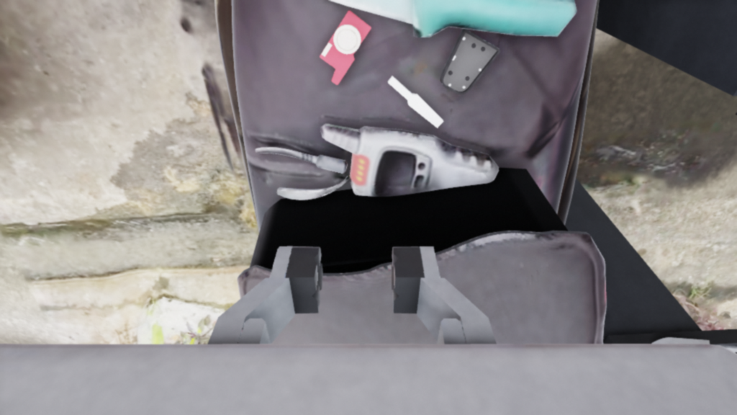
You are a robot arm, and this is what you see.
In this photo, of point [620, 9] and the dark gray tapered plate located at [463, 55], the one closer to the camera is the dark gray tapered plate located at [463, 55].
The 3D distance between the white pry strip located at [414, 102] and the dark gray tapered plate located at [463, 55] comes to 5 cm.
Point [417, 350] has a depth from the camera of 9 cm.
The z-distance from the camera to point [358, 202] is 31 cm.
Comparing the white pry strip located at [414, 102] with point [282, 413], the object at greater depth is the white pry strip located at [414, 102].
